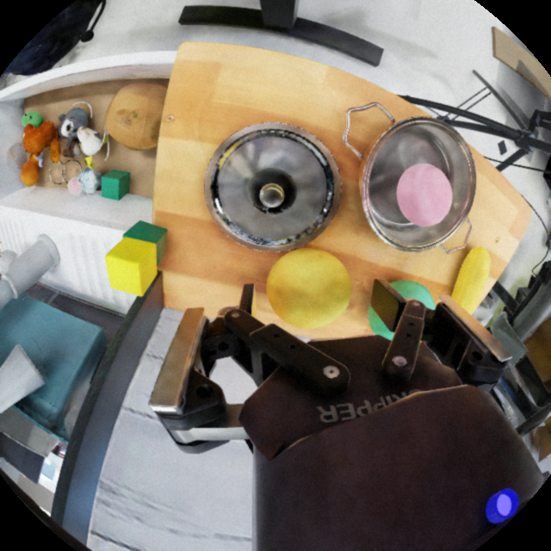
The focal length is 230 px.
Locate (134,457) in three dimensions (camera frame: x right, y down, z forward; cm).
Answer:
(-10.1, 13.1, 11.0)

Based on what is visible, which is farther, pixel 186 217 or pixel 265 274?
pixel 265 274

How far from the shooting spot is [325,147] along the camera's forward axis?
0.462 feet

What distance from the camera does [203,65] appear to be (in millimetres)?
108

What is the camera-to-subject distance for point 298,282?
15.3cm

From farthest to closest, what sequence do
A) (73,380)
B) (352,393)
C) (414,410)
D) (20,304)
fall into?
(20,304), (73,380), (352,393), (414,410)

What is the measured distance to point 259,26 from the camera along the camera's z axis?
382 mm

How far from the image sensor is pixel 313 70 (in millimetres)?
112

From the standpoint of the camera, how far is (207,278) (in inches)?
8.30

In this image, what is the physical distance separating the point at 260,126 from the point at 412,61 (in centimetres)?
78.9

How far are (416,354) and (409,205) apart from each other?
94 millimetres

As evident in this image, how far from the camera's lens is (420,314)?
102 mm

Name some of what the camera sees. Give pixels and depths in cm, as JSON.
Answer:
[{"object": "yellow cube", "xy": [125, 266], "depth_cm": 13.3}, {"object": "pink round toy", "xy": [424, 191], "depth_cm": 11.3}, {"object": "small silver pot", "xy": [393, 155], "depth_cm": 14.3}, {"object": "yellow ball shaped fruit", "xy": [318, 277], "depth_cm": 15.0}, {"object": "silver pot lid", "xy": [264, 207], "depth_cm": 16.7}]

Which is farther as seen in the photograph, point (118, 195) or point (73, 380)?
point (118, 195)

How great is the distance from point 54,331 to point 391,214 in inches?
12.97

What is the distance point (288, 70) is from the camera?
0.368 feet

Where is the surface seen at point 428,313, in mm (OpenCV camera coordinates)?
(86, 22, 112)

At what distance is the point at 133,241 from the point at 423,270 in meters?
0.259
